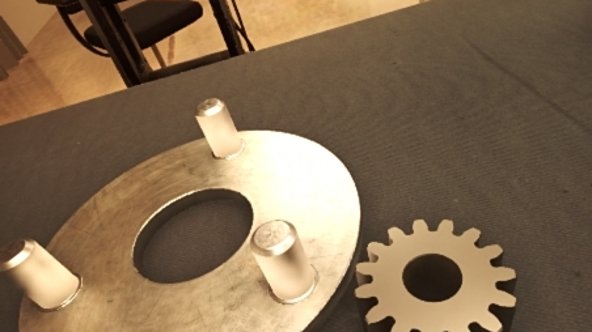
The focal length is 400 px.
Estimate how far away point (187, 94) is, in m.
0.269
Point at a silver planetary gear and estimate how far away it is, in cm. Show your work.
Location: (461, 289)
Edges: (357, 306), (515, 306)
Size in the image = 515 - 357 = 158 px
True size: about 4.0 cm
Depth = focal length * true size / size in the image = 400 * 4.0 / 158 = 10.1 cm
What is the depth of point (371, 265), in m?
0.111
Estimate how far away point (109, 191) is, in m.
0.192
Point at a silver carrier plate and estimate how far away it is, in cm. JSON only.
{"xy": [97, 313], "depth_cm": 14.1}
